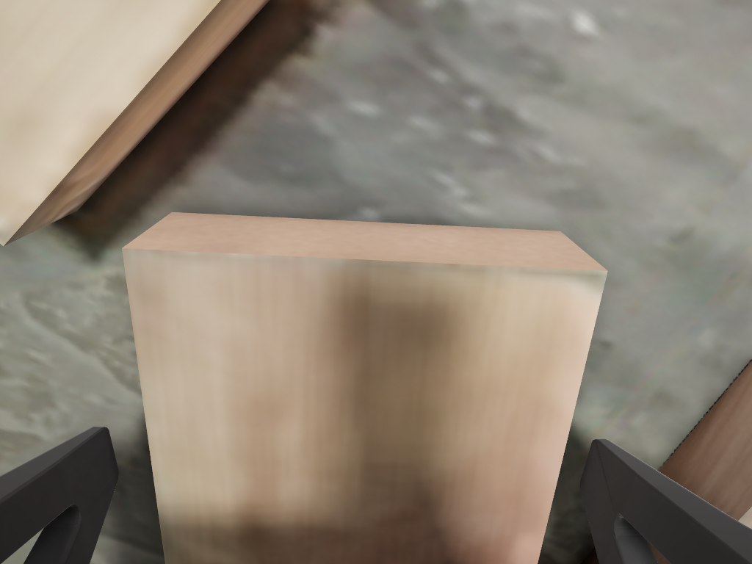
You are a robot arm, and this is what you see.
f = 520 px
For alignment with the surface at (515,136), the direction of travel is right.
On the wrist cam picture, the surface at (515,136) is away from where the fingers aim, vertically, by 61 mm up.
You point straight at the surface at (281,13) after moving 12 mm to the left and 83 mm up.
Lining the jaws up with the surface at (721,23) requires a translation of 70 mm to the right and 82 mm up.
The forward offset of the surface at (721,23) from the gripper's fingertips along the approach axis is 27 mm.
